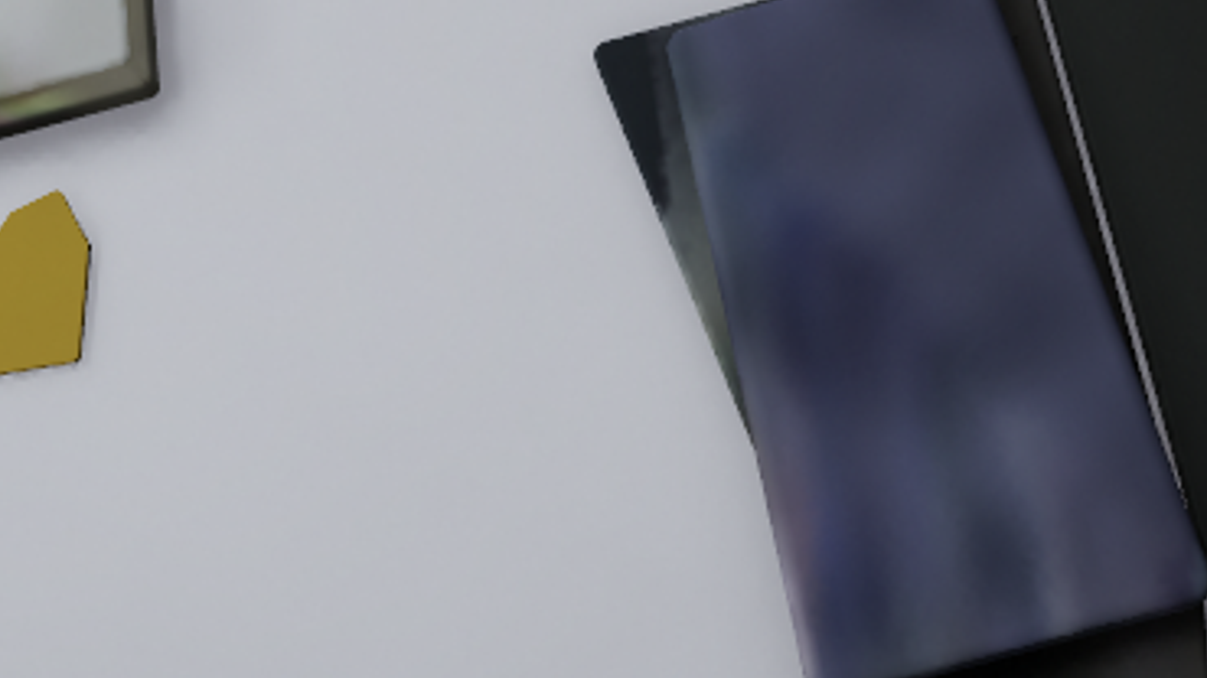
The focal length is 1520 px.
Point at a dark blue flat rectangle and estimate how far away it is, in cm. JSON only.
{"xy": [882, 471], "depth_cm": 40.4}
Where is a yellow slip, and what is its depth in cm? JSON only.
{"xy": [8, 301], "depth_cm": 52.4}
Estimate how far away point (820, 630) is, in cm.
39.3
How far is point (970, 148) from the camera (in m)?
0.431
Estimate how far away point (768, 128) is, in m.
0.450
